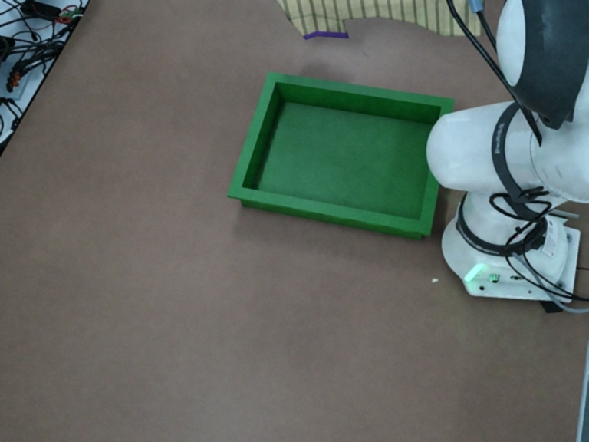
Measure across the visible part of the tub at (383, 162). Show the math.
Actual span ≈ 28.4 cm
Edges: (327, 222), (352, 83)
Span in pixels = sqrt((352 - 327)^2 + (222 - 83)^2) = 141 px
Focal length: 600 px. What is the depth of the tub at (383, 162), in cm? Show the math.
Depth = focal length * actual span / span in pixels = 600 * 28.4 / 141 = 120.9 cm
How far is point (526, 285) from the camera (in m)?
1.011
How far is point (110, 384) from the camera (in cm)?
104.2
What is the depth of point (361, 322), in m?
1.044
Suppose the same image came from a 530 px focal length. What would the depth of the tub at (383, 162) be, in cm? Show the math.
Depth = focal length * actual span / span in pixels = 530 * 28.4 / 141 = 106.8 cm
